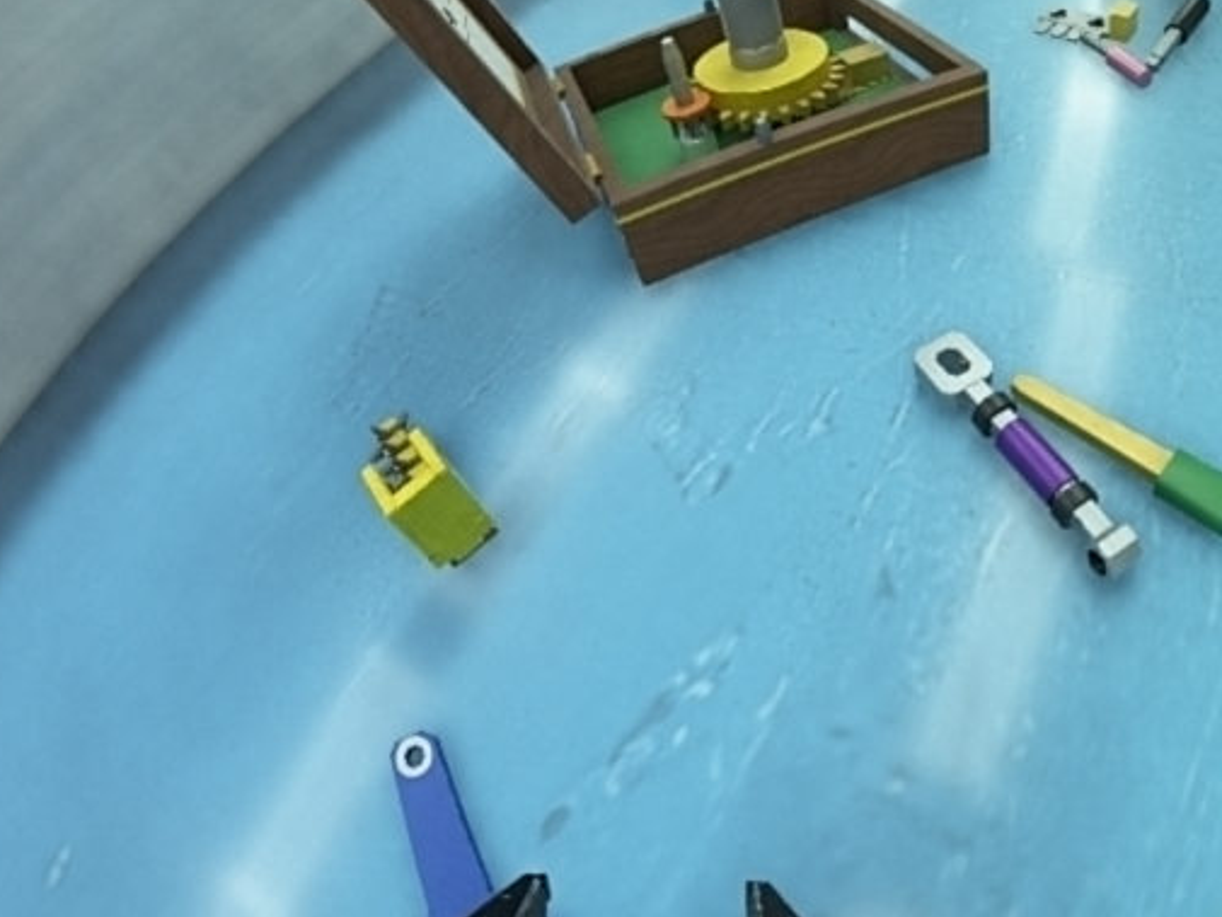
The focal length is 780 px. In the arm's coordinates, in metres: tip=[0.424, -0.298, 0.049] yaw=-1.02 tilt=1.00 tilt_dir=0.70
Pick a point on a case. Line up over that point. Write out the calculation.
Case: pixel (502, 90)
Going straight down, the gripper lands at: (745, 908)
Offset right in the image ≈ -0.056 m
Offset up in the image ≈ 0.216 m
Image right, in the arm's axes = (cos(yaw), sin(yaw)) = (cos(-1.02), sin(-1.02)) = (0.523, -0.852)
Image up, in the arm's axes = (-sin(yaw), cos(yaw)) = (0.852, 0.523)
Move = offset right × image right + offset up × image up = -0.056 × (0.523, -0.852) + 0.216 × (0.852, 0.523) = (0.155, 0.161) m
Target = tip + move = (0.424, -0.298) + (0.155, 0.161) = (0.579, -0.137) m
Distance to move = √(0.155² + 0.161²) = 0.223 m
Lined up before moving (within 0.02 m)? 0.223 ≥ 0.02, so no
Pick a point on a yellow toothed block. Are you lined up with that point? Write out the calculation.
Yellow toothed block: pixel (429, 504)
Going straight down, the gripper lands at: (745, 908)
Offset right in the image ≈ -0.077 m
Offset up in the image ≈ 0.098 m
Image right, in the arm's axes = (cos(yaw), sin(yaw)) = (cos(-1.02), sin(-1.02)) = (0.523, -0.852)
Image up, in the arm's axes = (-sin(yaw), cos(yaw)) = (0.852, 0.523)
Move = offset right × image right + offset up × image up = -0.077 × (0.523, -0.852) + 0.098 × (0.852, 0.523) = (0.043, 0.117) m
Target = tip + move = (0.424, -0.298) + (0.043, 0.117) = (0.467, -0.181) m
Distance to move = √(0.043² + 0.117²) = 0.125 m
Lined up (within 0.02 m)? 0.125 ≥ 0.02, so no
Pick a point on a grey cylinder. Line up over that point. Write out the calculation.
Grey cylinder: pixel (780, 59)
Going straight down, the gripper lands at: (745, 908)
Offset right in the image ≈ 0.031 m
Offset up in the image ≈ 0.313 m
Image right, in the arm's axes = (cos(yaw), sin(yaw)) = (cos(-1.02), sin(-1.02)) = (0.523, -0.852)
Image up, in the arm's axes = (-sin(yaw), cos(yaw)) = (0.852, 0.523)
Move = offset right × image right + offset up × image up = 0.031 × (0.523, -0.852) + 0.313 × (0.852, 0.523) = (0.283, 0.137) m
Target = tip + move = (0.424, -0.298) + (0.283, 0.137) = (0.707, -0.161) m
Distance to move = √(0.283² + 0.137²) = 0.314 m
Lined up before moving (within 0.02 m)? 0.314 ≥ 0.02, so no
